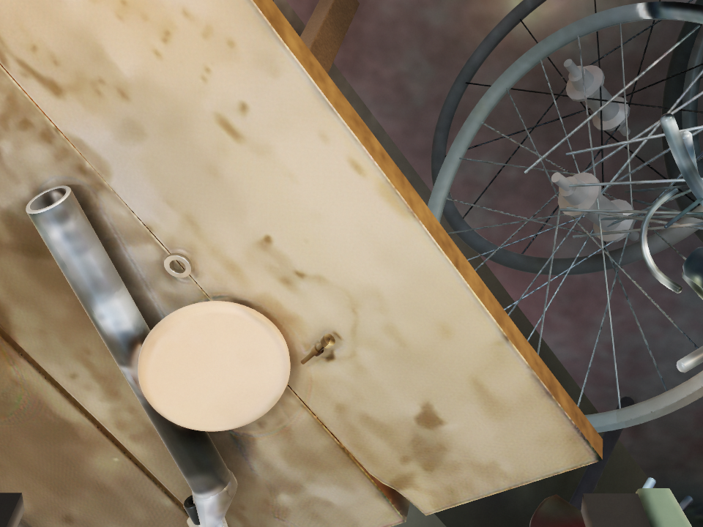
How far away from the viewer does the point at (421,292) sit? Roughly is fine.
~23 in.
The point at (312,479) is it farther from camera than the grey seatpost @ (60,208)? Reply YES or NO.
YES.
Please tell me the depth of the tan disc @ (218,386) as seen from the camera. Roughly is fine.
~25 in.
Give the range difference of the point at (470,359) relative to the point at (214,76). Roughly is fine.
~3 in.
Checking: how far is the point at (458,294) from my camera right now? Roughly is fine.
~23 in.
